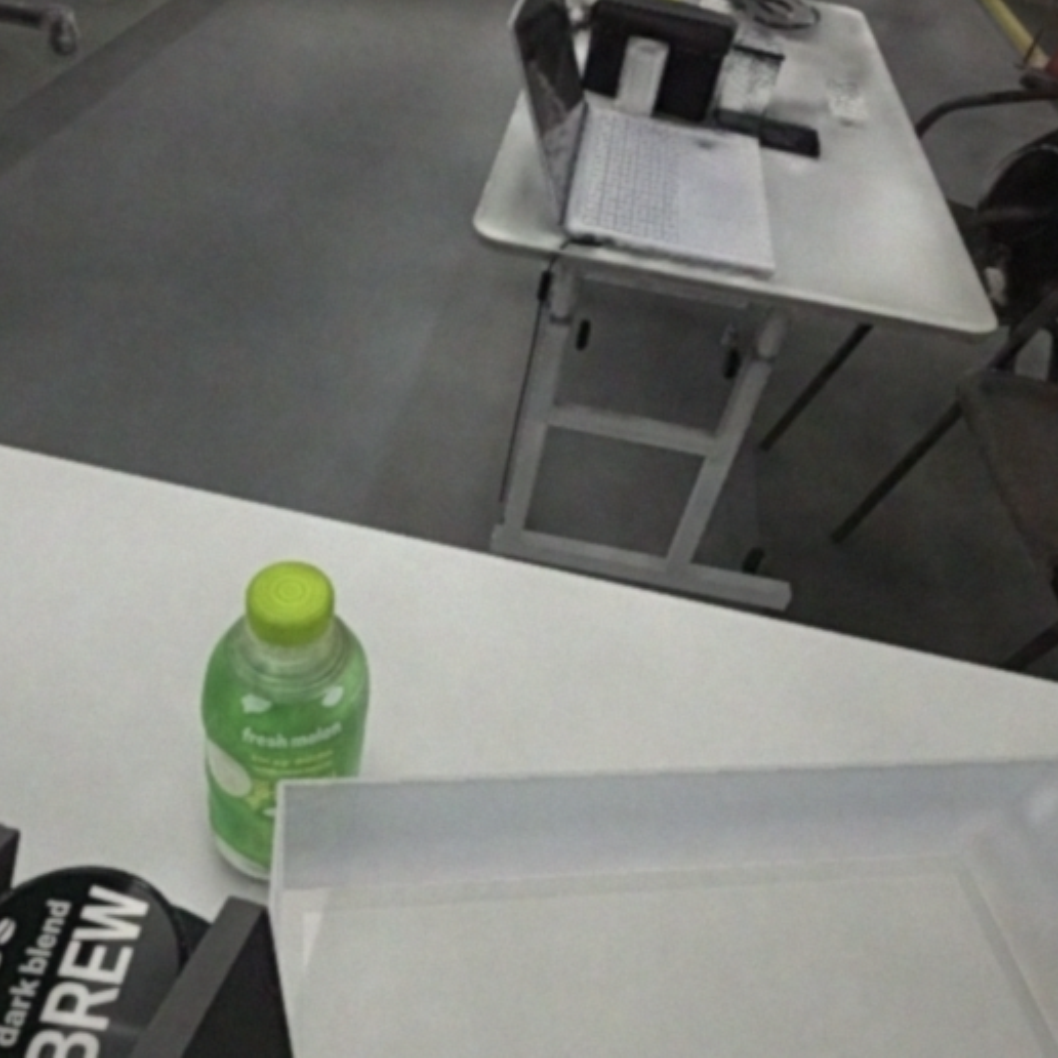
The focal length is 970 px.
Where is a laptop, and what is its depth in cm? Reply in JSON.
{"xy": [663, 206], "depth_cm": 115.3}
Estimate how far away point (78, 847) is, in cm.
41.0
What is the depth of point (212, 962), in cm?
14.3
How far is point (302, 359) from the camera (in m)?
1.969
